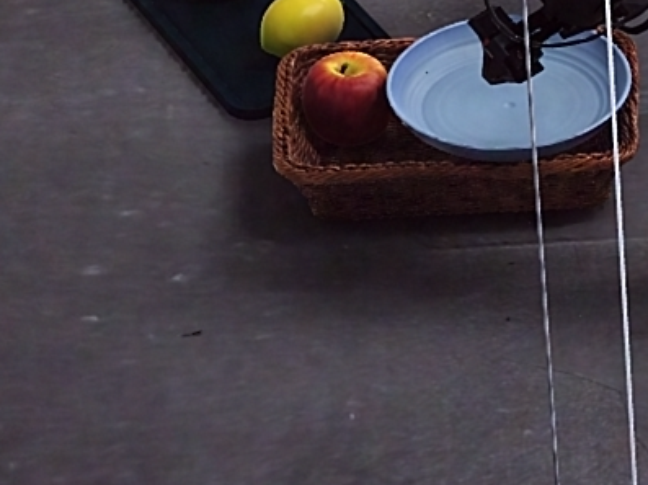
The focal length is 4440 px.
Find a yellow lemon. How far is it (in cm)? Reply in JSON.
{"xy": [315, 10], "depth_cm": 371.7}
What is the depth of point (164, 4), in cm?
383.3
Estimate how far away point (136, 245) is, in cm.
353.9
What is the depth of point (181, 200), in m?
3.59
